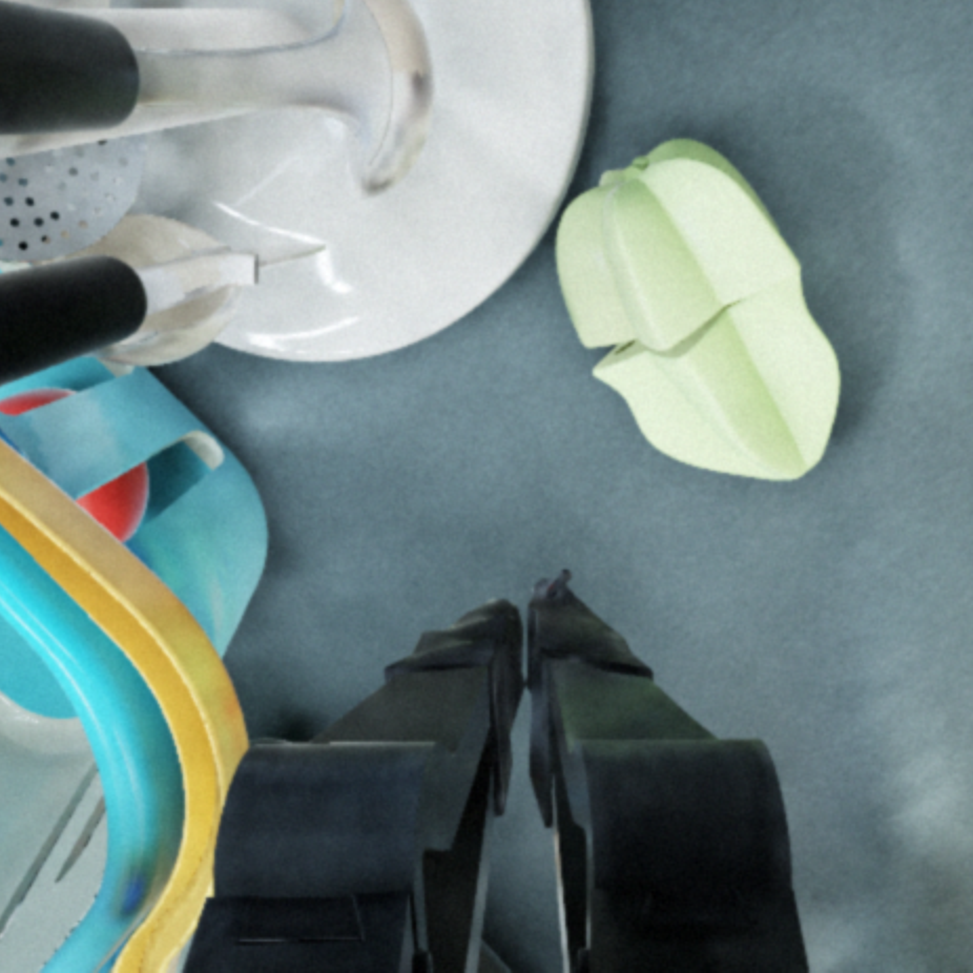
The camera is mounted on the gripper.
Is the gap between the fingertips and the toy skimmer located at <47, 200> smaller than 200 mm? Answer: Yes
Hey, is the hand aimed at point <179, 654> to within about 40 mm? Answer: No
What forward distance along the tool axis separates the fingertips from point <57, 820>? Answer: Measured along the approach axis, the fingertips are short of point <57, 820> by 104 mm.
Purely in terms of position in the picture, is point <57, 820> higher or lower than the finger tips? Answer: In the picture, point <57, 820> appears lower than the finger tips.
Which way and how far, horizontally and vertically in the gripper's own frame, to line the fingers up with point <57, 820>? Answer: The sideways and vertical offset from the gripper's axis to point <57, 820> is 126 mm to the left and 115 mm down.
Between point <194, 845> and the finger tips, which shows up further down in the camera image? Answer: Point <194, 845> is further down in the camera image.
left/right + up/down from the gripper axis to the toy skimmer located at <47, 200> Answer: To center the toy skimmer located at <47, 200> on the tool axis, the gripper moves 102 mm to the left and 46 mm up.
